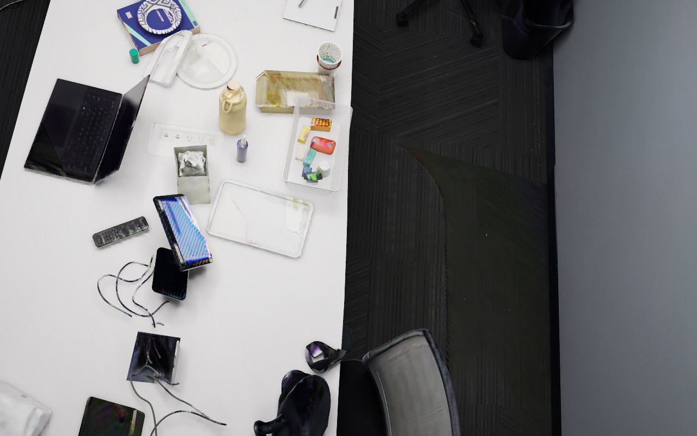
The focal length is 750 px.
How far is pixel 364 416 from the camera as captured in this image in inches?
106.74

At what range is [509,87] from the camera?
381.0 cm

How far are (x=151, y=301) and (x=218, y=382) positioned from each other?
1.118ft

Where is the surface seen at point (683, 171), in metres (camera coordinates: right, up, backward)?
(1.117, 0.155, -2.511)

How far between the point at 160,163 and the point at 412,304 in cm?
135.3

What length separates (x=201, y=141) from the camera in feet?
8.61

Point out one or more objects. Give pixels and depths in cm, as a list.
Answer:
- red container (326, 144): 263.3 cm
- grey box (192, 183): 246.7 cm
- black laptop (89, 125): 256.5 cm
- white board (316, 17): 284.7 cm
- round white disc (214, 52): 274.2 cm
- plastic bin lid (276, 234): 255.4 cm

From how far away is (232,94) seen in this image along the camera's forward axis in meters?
2.43

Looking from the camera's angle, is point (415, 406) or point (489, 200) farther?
point (489, 200)

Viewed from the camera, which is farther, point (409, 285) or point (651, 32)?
point (409, 285)

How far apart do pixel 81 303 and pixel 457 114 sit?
6.797 feet

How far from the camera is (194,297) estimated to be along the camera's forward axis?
2.45 meters

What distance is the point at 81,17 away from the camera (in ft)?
8.87

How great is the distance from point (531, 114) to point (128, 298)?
226.3 centimetres

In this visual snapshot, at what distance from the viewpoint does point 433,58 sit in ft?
12.45

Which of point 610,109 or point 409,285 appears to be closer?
point 610,109

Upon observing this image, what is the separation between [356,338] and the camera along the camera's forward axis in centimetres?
328.3

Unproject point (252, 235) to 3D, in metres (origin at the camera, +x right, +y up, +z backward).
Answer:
(-0.324, -0.058, -2.540)
